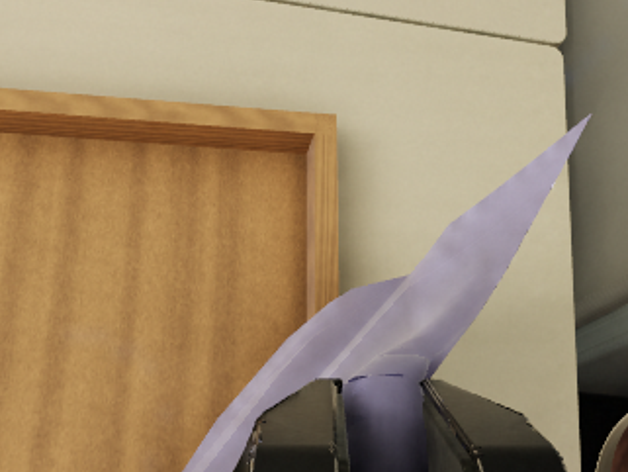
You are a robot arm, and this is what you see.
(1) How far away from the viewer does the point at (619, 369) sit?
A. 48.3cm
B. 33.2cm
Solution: B. 33.2cm
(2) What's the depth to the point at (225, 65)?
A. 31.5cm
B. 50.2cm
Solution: A. 31.5cm
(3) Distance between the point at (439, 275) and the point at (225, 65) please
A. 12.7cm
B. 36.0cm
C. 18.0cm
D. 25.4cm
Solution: C. 18.0cm
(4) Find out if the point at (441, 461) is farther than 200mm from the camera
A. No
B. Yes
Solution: A. No
